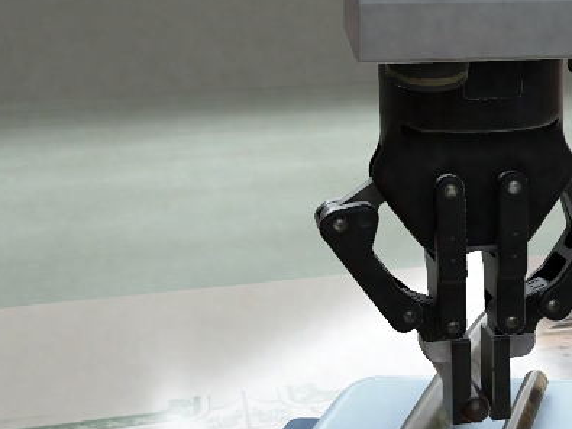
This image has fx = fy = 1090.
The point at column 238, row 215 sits 86.5 inches from the camera.
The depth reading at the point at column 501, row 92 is 15.6 inches.
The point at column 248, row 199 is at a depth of 93.1 inches.
